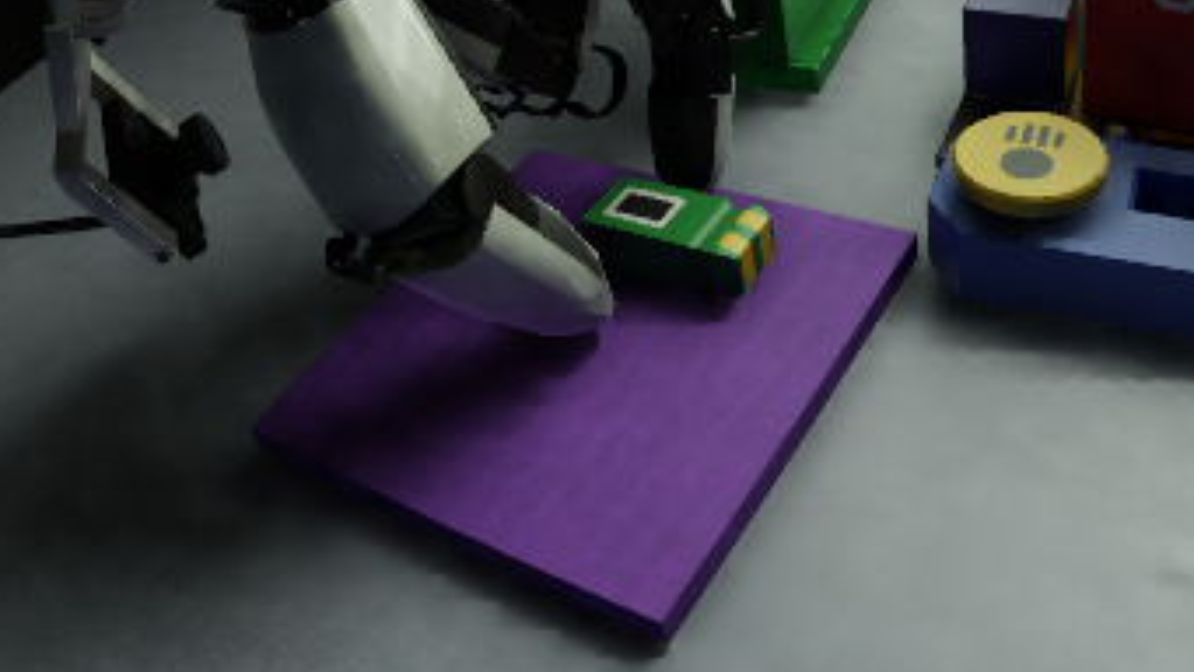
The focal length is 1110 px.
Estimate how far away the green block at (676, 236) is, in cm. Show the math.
Real size ≈ 4.7 cm
Edges: (585, 216), (769, 257)
Size in the image = √((769 − 585)² + (257 − 216)²) = 189 px
Distance from the camera = focal length × real size ÷ size in the image = 1110 × 4.7 ÷ 189 = 27.6 cm
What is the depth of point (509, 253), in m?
0.222
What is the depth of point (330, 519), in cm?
24.1
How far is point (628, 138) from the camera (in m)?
0.339
